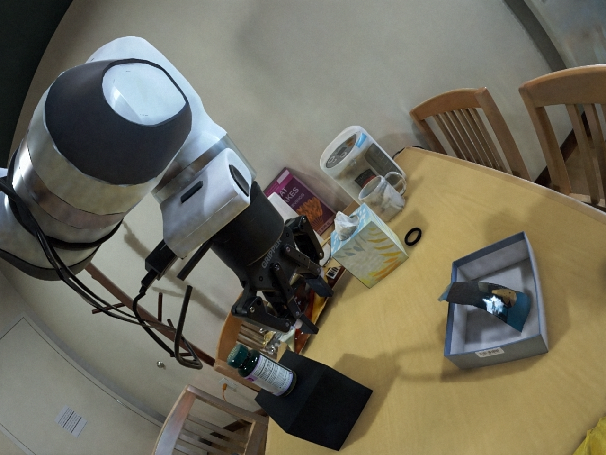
**Question:** Please tell me whether the tissue box at [368, 239] or the bottle at [260, 376] is farther from the camera.
**Answer:** the tissue box

**Question:** Estimate depth: the chair at [546, 93].
**Answer:** 35.5 centimeters

**Question:** ok so the wrapped snack bar at [510, 313] and the black box at [326, 414], which one is further away from the camera in this shot
**Answer:** the black box

**Question:** Guess how far the spot at [400, 134] is from the lens.
**Answer:** 107.8 centimeters

**Question:** How far does the camera sit from the spot at [181, 27]?
**Answer:** 91.4 centimeters

**Question:** Is the spot at [539, 191] nearer the camera than the spot at [101, 209], or is it the reverse?
**Answer:** the spot at [101, 209]

